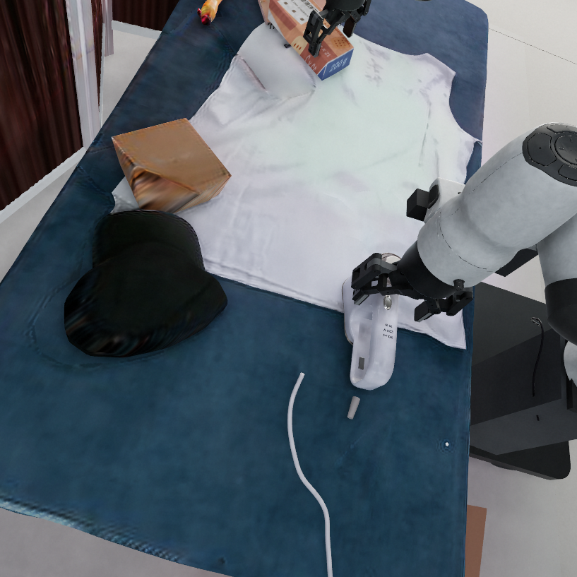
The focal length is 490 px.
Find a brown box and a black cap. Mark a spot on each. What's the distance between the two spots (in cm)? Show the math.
Brown box: at (179, 160), depth ≈ 74.9 cm
Black cap: at (147, 248), depth ≈ 68.6 cm
Offset across the image ≈ 14.3 cm
Depth offset = 74.9 − 68.6 = 6.3 cm
Distance = √(offset across the image² + depth offset²) = √(14.3² + 6.3²) = 15.6 cm
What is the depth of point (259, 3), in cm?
103.4
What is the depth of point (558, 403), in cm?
82.0
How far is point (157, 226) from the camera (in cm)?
72.5
